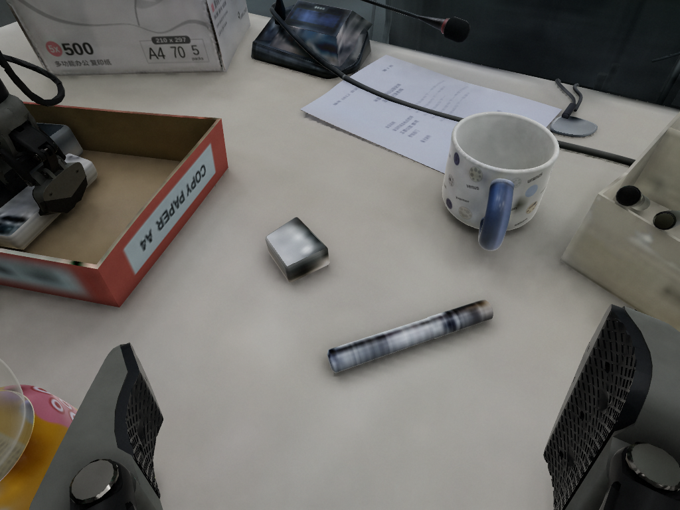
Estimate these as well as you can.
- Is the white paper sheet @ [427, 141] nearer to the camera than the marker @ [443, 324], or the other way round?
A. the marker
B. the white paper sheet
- A
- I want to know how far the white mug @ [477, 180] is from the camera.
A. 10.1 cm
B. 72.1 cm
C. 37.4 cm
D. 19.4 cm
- C
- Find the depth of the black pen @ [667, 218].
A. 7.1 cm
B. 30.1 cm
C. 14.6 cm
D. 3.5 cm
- B
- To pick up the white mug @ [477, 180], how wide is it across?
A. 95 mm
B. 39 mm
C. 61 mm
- A
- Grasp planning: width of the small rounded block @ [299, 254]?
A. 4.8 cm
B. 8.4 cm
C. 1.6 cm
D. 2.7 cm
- A
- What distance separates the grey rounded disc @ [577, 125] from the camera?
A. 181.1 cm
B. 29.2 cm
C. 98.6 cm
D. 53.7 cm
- D
